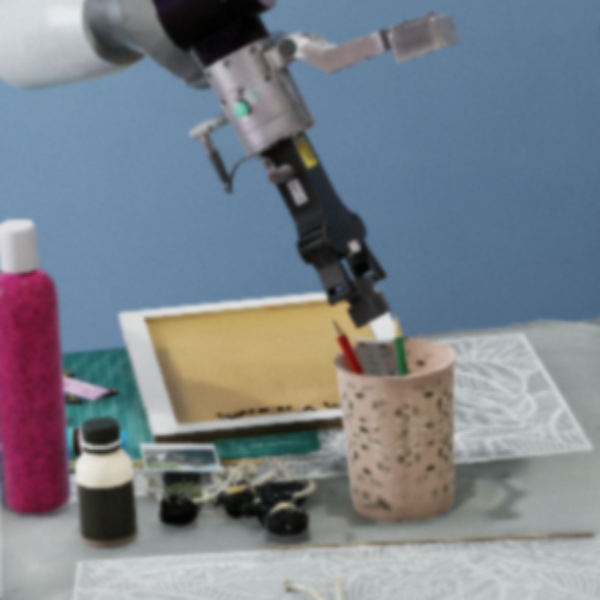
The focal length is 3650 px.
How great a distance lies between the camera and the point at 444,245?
3.767m

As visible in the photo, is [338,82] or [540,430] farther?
[338,82]

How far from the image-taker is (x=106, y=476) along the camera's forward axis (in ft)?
9.016

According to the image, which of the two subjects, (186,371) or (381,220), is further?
(381,220)

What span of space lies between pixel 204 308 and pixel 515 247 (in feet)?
1.915

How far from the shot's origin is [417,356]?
2820mm

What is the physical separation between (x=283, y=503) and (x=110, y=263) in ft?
3.350

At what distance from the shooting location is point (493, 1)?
3.693 meters

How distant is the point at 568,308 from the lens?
12.456ft

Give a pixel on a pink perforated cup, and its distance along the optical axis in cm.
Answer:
(420,415), 275.1 cm

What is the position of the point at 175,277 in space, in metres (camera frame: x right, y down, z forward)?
(-0.128, -0.023, 3.758)

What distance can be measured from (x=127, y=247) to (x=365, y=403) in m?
1.027

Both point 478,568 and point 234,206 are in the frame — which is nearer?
point 478,568

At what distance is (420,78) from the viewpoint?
3712mm

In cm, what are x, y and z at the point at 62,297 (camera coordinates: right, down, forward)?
(-24.5, -0.2, 375.7)

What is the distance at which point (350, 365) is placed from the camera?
2.750 m

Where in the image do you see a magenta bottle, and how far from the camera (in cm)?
(15, 352), 279.0 cm

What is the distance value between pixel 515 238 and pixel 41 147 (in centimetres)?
49.8

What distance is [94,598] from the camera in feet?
8.767
